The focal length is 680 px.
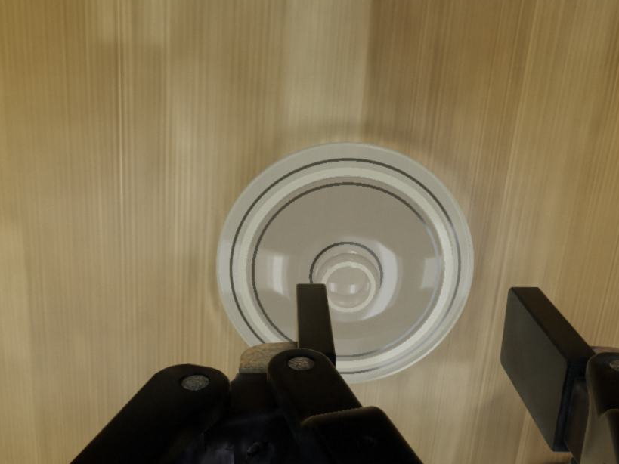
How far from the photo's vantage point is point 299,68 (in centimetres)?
23.0

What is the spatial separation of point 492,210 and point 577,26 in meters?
0.07

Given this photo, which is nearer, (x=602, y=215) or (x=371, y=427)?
(x=371, y=427)

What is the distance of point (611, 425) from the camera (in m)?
0.10

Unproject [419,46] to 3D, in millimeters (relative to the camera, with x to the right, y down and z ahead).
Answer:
(37, -62, 229)

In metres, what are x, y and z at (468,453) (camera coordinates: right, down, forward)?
(0.066, 0.091, 0.281)

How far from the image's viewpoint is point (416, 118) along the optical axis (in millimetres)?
237

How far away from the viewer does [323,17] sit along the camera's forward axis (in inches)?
8.87

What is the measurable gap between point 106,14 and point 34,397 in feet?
0.49

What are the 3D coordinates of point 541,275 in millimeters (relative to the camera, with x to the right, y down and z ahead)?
(87, 16, 257)

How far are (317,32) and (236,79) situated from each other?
1.23 inches

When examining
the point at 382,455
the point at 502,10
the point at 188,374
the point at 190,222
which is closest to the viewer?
the point at 382,455

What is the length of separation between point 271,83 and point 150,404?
0.15 m

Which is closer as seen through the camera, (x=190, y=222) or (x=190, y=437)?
(x=190, y=437)

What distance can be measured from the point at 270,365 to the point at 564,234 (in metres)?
0.17

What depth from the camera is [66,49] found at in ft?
0.74

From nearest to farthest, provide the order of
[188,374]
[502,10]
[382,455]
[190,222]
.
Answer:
[382,455], [188,374], [502,10], [190,222]

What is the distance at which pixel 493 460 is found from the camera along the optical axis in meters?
0.28

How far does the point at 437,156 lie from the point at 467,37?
0.04m

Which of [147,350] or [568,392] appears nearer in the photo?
[568,392]

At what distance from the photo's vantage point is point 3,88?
9.06 inches

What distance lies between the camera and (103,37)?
226 mm

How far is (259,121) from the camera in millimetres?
236
